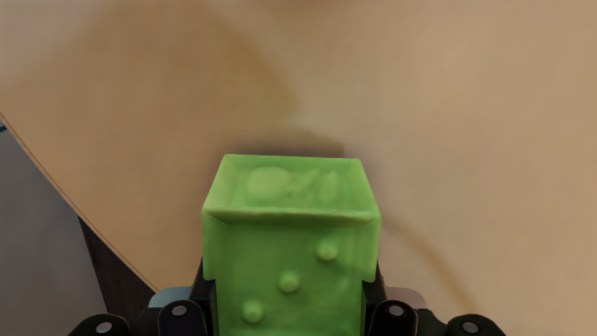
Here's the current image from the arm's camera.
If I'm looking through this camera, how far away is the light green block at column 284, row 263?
15.1 cm.

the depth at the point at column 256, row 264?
15.1 cm.

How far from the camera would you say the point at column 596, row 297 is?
23.2 cm.

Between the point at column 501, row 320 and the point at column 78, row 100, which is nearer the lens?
The point at column 78, row 100.

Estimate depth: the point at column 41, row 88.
19.9 cm.

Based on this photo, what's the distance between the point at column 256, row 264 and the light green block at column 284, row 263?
0.9 cm.

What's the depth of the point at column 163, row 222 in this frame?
21.8 cm.

